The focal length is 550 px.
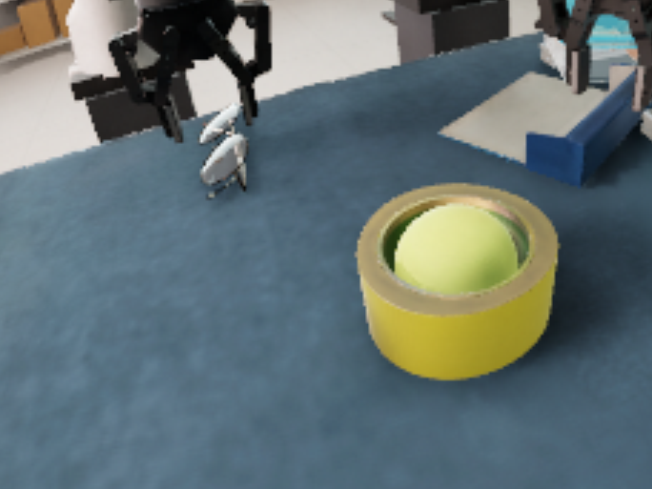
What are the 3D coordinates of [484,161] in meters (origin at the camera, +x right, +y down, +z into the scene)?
(0.124, -0.063, 0.412)

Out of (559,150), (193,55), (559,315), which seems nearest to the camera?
(559,315)

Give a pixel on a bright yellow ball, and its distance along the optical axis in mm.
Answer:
(447, 258), 254 mm

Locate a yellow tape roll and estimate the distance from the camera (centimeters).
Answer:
[421,330], 24.8 centimeters

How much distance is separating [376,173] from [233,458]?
9.83 inches

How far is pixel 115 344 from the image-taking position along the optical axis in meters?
0.321

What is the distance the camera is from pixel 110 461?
0.841 ft

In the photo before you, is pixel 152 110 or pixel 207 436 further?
pixel 152 110

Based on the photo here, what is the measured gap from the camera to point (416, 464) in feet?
0.773

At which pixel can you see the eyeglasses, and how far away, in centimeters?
(233, 152), 43.7 centimeters

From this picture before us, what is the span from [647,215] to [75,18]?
685 millimetres

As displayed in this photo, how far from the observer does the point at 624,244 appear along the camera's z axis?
0.312m

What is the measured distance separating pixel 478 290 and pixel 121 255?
26.0cm

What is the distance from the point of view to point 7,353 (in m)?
0.322

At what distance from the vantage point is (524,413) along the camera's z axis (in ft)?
0.799

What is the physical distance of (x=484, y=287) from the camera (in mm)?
254

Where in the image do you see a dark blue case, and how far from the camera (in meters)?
(547,124), 0.432 meters

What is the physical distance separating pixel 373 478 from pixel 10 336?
0.843 ft

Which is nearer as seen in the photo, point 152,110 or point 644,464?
point 644,464

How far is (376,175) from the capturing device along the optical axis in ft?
1.380

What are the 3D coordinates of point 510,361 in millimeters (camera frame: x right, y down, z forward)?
(91, 62, 266)
